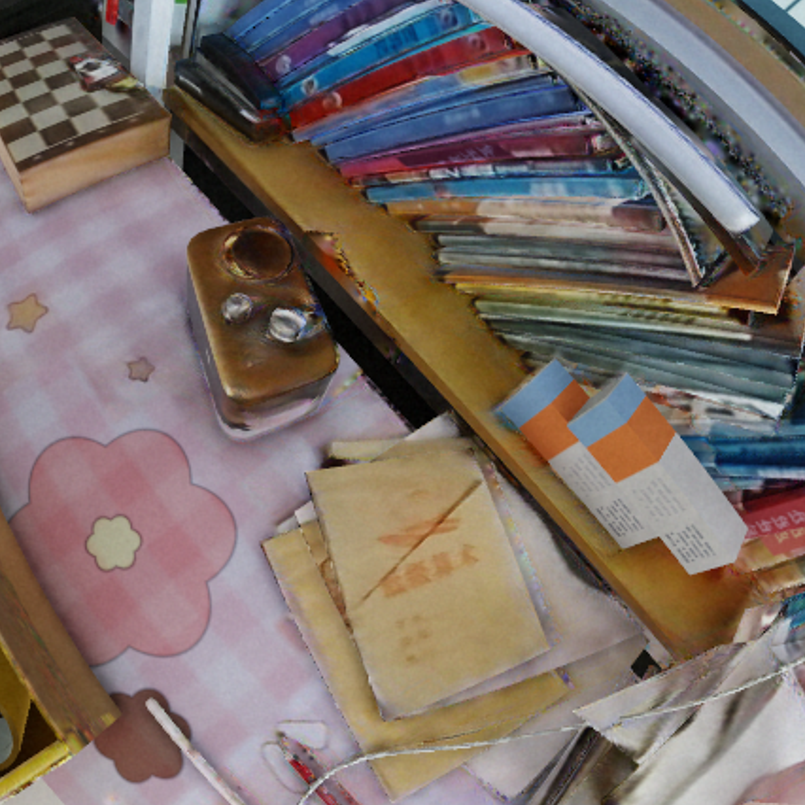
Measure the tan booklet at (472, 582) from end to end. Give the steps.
Physical size ≈ 18.6 cm
Endpoints: (409, 435), (515, 681)
Apparent size = √((515 − 409)² + (681 − 435)²) = 268 px
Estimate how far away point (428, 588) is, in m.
0.322
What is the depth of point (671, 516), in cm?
31.0
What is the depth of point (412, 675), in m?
0.296
